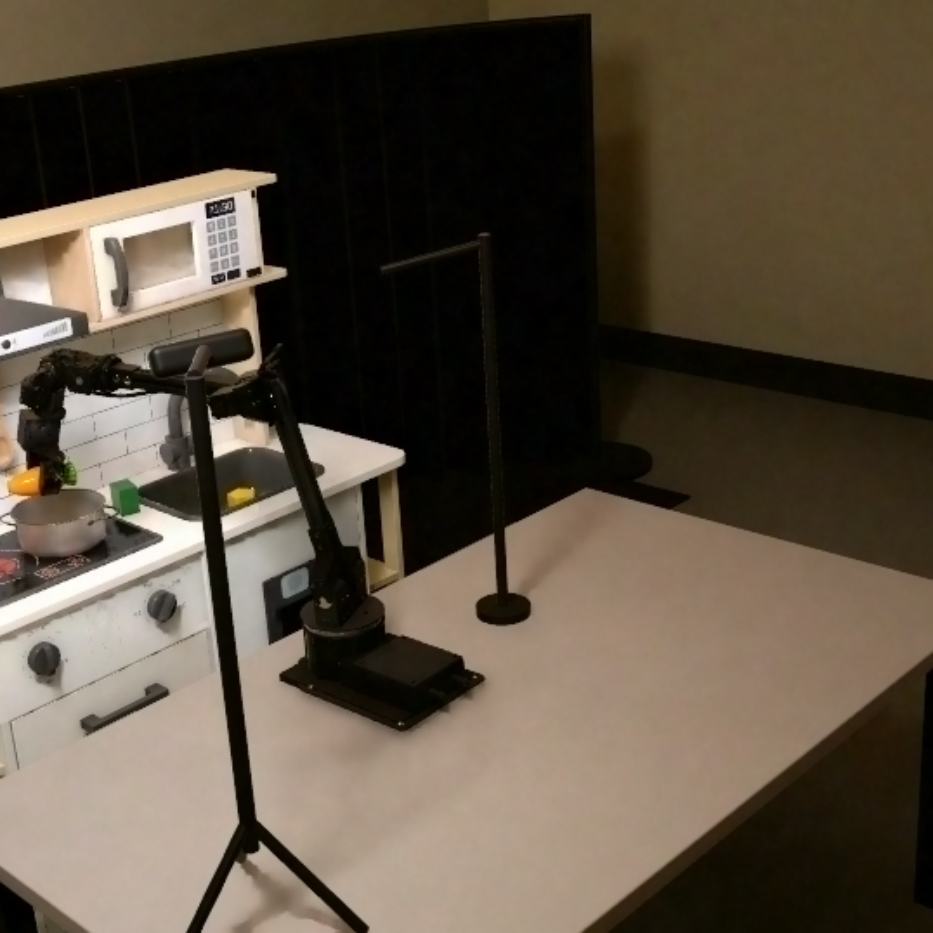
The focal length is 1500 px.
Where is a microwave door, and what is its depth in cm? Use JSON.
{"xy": [120, 248], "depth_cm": 193.5}
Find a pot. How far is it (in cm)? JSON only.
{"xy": [44, 528], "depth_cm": 187.1}
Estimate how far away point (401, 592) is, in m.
2.00
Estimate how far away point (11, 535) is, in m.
1.98
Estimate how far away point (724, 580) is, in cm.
195.5
